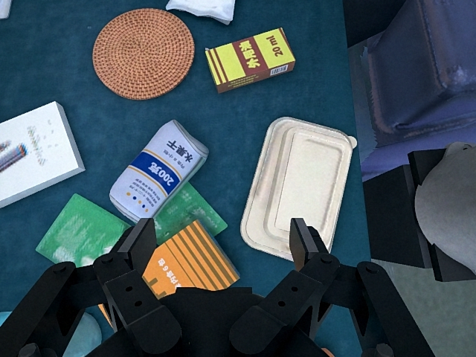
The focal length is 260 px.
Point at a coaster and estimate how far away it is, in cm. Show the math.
Location: (132, 42)
Endpoints: (108, 88), (178, 18)
Apparent size = sqrt((178 - 108)**2 + (88 - 18)**2) = 99 px
Physical size ~ 15.6 cm
Depth = focal length * physical size / apparent size = 260 * 15.6 / 99 = 41.0 cm
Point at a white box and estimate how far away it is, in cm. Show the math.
Location: (53, 154)
Endpoints: (15, 117), (44, 188)
Apparent size = sqrt((44 - 15)**2 + (188 - 117)**2) = 77 px
Physical size ~ 11.2 cm
Depth = focal length * physical size / apparent size = 260 * 11.2 / 77 = 37.8 cm
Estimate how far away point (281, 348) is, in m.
0.083
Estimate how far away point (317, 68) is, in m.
0.404
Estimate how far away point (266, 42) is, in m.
0.387
